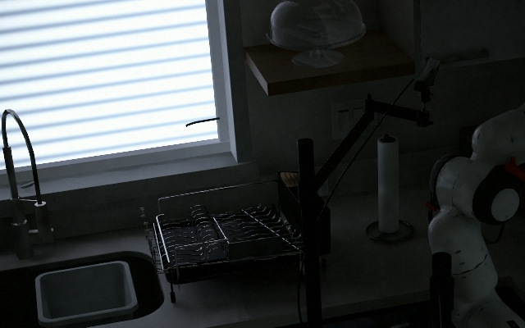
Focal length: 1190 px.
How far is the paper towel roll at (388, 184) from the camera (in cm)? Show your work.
True size: about 5.8 cm
Endpoints: (378, 184), (398, 184)
Size in the image = 398 - 378 = 20 px
Depth = focal length * true size / size in the image = 1190 * 5.8 / 20 = 345.1 cm
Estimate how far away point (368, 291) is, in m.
3.223
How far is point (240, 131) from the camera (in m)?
3.619
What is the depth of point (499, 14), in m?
3.302
